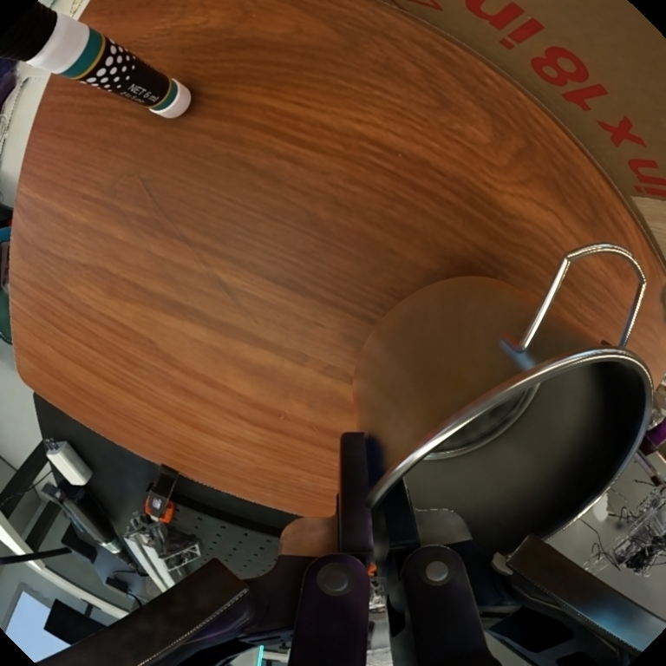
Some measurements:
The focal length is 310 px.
Along the line the hand is pointing, how far ahead of the fingertips does the white charger seen at (62,462) lie, in centimeters? Leave out the unit.
7.3
How far to the left or right of where the gripper is pointing is the white charger seen at (62,462), in centimeters? Leave out the unit. Use signs: + is right.
-29.5
